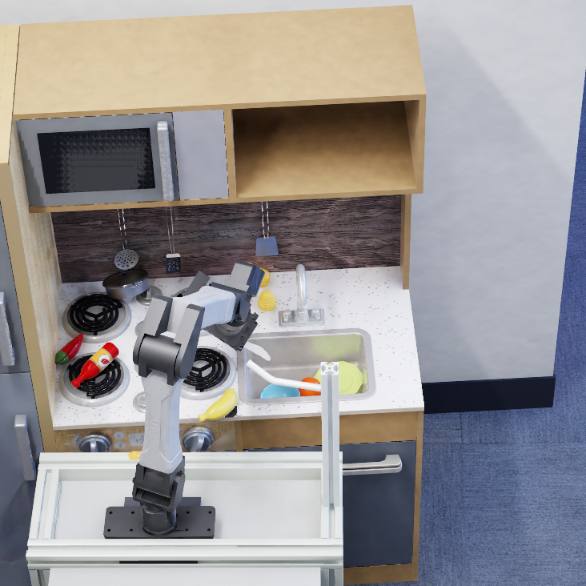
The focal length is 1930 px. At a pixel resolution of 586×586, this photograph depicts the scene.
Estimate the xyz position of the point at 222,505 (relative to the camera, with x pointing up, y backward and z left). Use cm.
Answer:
(-39.2, -356.0, 12.9)

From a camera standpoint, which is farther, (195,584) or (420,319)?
(420,319)

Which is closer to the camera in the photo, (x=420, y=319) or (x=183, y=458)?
(x=183, y=458)

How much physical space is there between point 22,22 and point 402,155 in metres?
0.750

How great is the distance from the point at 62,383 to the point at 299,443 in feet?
1.556

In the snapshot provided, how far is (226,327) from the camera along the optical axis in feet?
11.698

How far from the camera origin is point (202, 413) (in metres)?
3.701

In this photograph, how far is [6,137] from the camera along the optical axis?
10.733 feet

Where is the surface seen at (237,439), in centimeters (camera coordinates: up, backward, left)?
(-28.5, -374.7, 10.8)

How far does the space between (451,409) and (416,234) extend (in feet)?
1.834

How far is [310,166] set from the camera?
11.581 ft

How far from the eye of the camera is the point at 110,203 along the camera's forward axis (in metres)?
3.472

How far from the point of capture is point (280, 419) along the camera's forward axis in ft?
12.179

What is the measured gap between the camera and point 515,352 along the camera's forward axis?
4.308 meters

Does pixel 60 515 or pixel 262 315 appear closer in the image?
pixel 60 515

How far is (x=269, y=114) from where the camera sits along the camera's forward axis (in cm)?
363.9

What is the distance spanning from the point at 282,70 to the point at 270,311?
664mm
